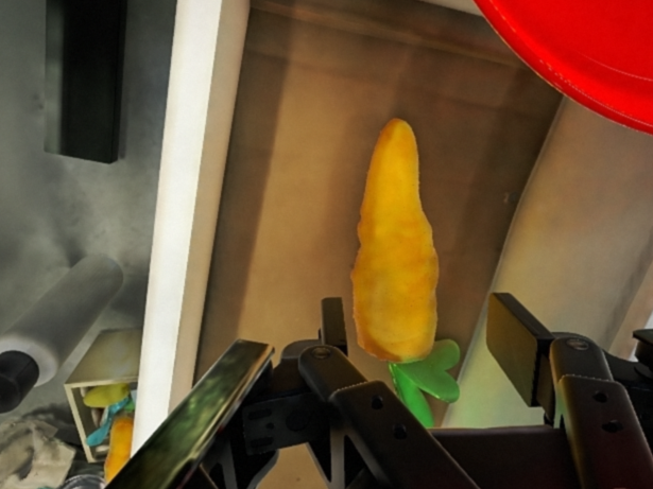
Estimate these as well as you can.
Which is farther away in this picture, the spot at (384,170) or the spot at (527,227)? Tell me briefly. The spot at (527,227).
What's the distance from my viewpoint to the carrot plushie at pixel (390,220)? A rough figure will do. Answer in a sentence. I'd say 20 cm.
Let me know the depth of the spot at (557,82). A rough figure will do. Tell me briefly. Around 10 cm.
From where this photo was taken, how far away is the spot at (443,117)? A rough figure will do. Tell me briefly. Depth: 22 cm.
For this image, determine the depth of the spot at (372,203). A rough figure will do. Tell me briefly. Close to 20 cm.
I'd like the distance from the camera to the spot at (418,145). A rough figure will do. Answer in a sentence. The camera is 22 cm from the spot at (418,145).
